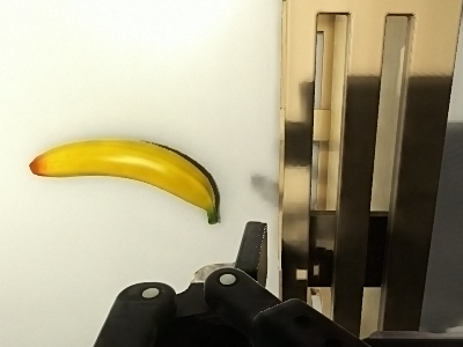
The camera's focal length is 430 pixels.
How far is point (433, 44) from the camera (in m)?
0.130
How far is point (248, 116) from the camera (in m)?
0.417
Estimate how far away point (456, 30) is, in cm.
12.9
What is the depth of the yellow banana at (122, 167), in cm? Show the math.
Actual size ≈ 15.4 cm
Edge pixels: (53, 148), (213, 193)
Size in the image = √((213 − 53)² + (193 − 148)²) = 166 px
Depth = focal length × actual size ÷ size in the image = 430 × 15.4 ÷ 166 = 39.9 cm
